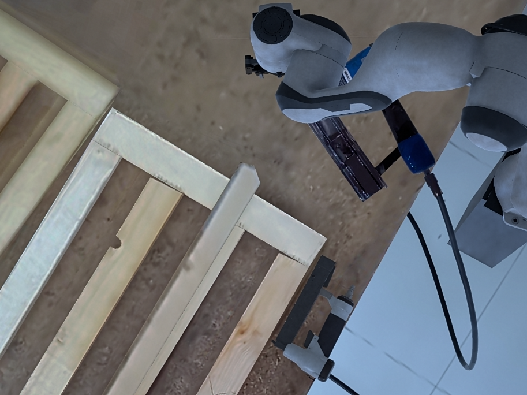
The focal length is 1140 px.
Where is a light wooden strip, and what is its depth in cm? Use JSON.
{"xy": [142, 354], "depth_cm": 231.3}
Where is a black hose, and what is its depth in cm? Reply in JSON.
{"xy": [452, 243], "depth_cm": 241.8}
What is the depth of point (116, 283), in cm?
235.3
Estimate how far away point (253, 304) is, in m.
2.334
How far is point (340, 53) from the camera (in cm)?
199.1
